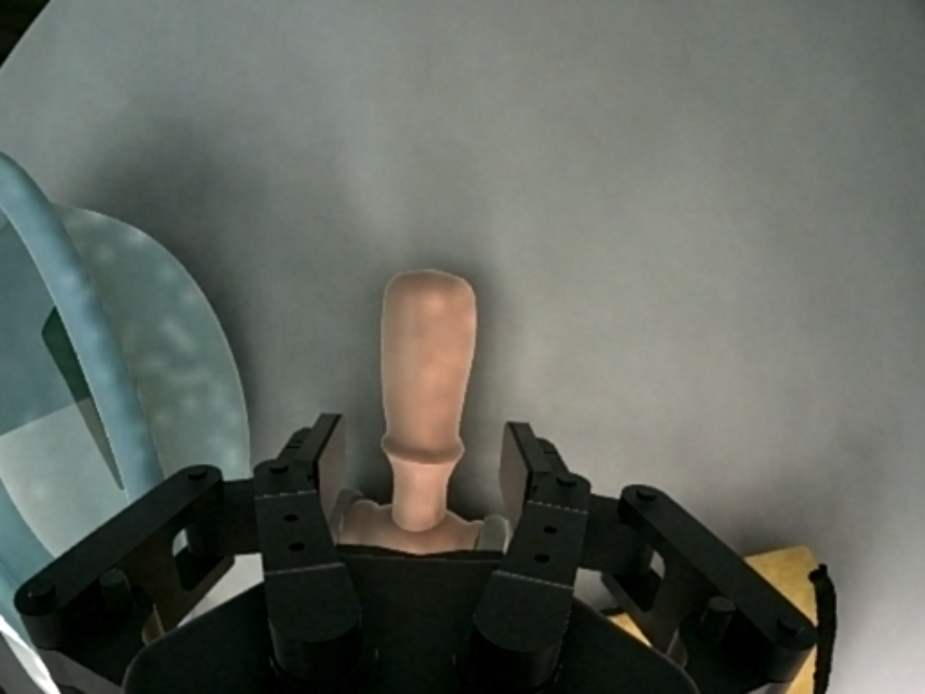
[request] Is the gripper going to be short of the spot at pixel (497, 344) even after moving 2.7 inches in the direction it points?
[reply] No.
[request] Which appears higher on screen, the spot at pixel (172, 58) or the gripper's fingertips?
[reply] In the frame, the spot at pixel (172, 58) appears higher than the gripper's fingertips.
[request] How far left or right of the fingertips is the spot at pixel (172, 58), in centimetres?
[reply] It's 12 centimetres left.
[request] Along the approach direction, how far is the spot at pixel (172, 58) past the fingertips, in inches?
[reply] Approximately 3 inches.
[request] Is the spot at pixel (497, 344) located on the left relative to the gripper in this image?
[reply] No.
